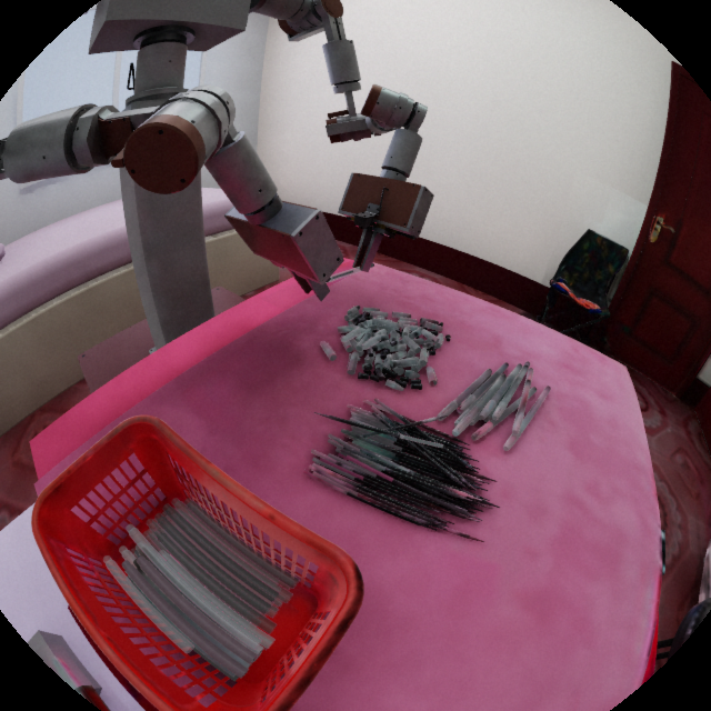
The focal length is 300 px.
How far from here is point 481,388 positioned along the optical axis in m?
0.382

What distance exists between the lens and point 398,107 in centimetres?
37.8

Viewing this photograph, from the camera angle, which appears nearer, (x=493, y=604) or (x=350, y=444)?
(x=493, y=604)

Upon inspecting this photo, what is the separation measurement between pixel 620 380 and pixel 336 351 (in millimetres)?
582

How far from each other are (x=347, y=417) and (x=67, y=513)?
297 millimetres

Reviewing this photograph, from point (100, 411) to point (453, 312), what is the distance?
612 millimetres

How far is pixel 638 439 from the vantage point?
1.081 feet

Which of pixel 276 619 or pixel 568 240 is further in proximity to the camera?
pixel 568 240

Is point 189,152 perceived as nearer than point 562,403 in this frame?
Yes

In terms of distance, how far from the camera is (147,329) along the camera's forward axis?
773 millimetres

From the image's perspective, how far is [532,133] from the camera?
4.182 ft

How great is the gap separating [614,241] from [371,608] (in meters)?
2.100

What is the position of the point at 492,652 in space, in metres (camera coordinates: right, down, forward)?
(0.111, 0.241, 0.140)

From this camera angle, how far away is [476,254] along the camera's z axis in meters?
1.929

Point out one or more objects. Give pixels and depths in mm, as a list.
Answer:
- loose pen barrel (219,577): 156 mm
- red plastic basket (347,582): 125 mm

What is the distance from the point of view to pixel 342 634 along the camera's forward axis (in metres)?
0.102

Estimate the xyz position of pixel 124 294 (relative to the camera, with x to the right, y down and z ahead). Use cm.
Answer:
(-98.0, -25.8, 100.2)

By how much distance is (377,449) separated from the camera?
0.972 ft
